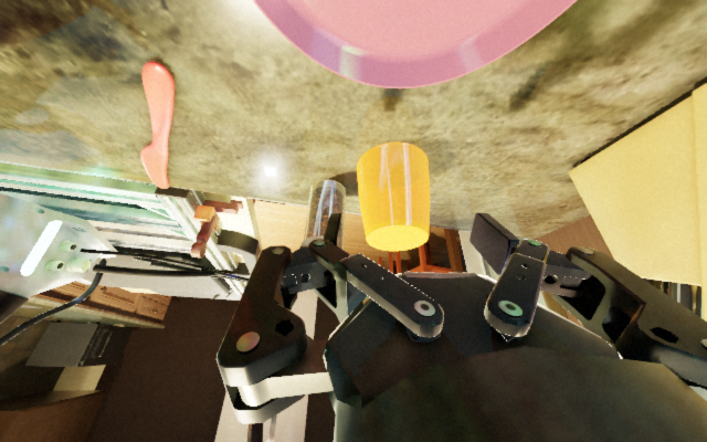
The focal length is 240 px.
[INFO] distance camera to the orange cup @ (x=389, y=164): 212 millimeters
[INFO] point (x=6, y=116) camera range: 207 millimeters
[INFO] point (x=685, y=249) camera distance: 162 millimeters
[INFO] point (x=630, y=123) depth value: 198 millimeters
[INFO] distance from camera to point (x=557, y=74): 166 millimeters
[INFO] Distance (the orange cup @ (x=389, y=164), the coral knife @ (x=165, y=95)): 184 millimeters
